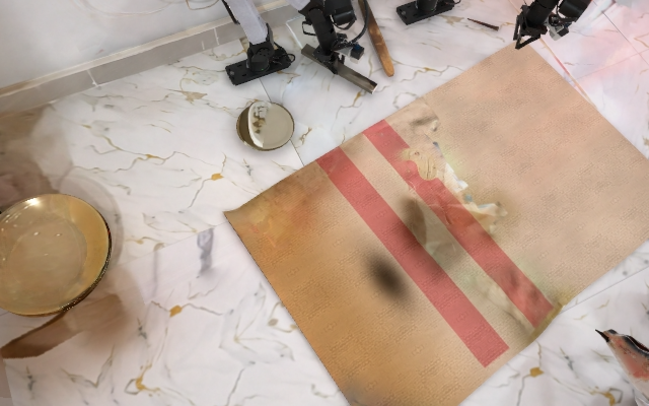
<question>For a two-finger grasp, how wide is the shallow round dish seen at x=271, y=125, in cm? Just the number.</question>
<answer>13</answer>
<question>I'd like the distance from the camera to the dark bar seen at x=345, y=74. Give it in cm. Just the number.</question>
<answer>157</answer>
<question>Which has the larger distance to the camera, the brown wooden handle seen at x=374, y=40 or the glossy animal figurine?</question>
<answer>brown wooden handle</answer>
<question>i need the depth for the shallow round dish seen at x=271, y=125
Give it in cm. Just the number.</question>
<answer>148</answer>
